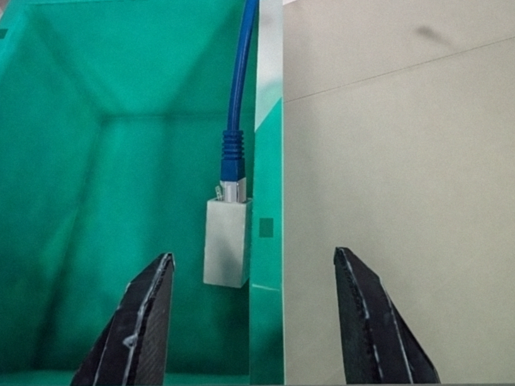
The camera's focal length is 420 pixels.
Give the lateral move that would center the gripper on the blue cable at x=237, y=189. 6 millimeters left
Is the pointing axis of your fingers within 50 millimeters of the surface at x=468, y=106? Nope
Figure out the distance from the fingertips to the surface at x=405, y=163. 123 millimeters
I need the approach-axis distance from the fingertips to the blue cable at x=237, y=189. 46 millimeters
How far are the gripper fingertips from the surface at x=500, y=12? 245 millimeters
How far should I advance the hand so its fingertips are level with the surface at x=468, y=106? 121 millimeters
